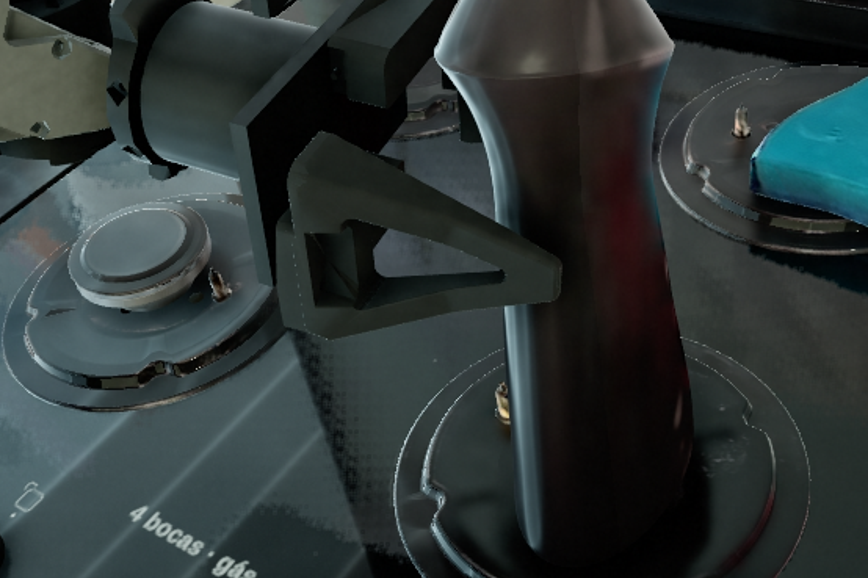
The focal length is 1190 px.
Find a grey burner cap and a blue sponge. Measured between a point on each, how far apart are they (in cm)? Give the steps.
Grey burner cap: pixel (140, 254), depth ≈ 56.7 cm
Blue sponge: pixel (829, 151), depth ≈ 54.1 cm
Difference in the image plane ≈ 32.3 cm
Depth difference = 56.7 - 54.1 = 2.6 cm
Total distance = sqrt(difference in the image plane^2 + depth difference^2) = sqrt(32.3^2 + 2.6^2) = 32.4 cm
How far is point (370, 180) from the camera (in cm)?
32.9
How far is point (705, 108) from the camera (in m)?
0.622
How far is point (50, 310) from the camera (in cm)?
58.9
